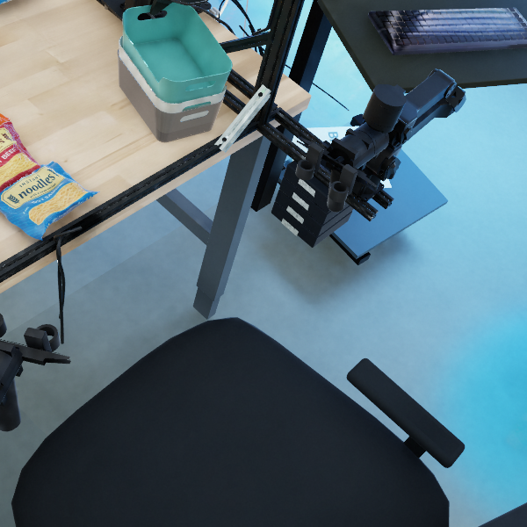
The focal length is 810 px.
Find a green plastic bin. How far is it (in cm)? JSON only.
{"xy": [163, 51], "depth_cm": 155.3}
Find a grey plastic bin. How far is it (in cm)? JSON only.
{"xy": [154, 117], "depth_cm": 148.6}
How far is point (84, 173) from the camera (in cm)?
142.7
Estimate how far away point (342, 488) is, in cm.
140.2
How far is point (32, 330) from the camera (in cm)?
97.0
